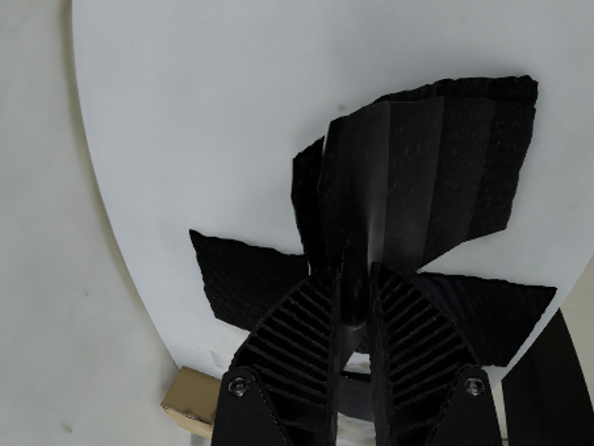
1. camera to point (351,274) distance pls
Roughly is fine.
roughly 4 in
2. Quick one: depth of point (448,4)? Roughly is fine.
roughly 7 in
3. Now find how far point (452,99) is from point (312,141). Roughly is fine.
roughly 5 in
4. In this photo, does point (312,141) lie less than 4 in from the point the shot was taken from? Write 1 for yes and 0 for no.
0
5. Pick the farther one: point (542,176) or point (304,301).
point (542,176)
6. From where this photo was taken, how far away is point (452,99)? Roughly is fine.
roughly 6 in
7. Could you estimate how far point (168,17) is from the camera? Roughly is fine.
roughly 9 in
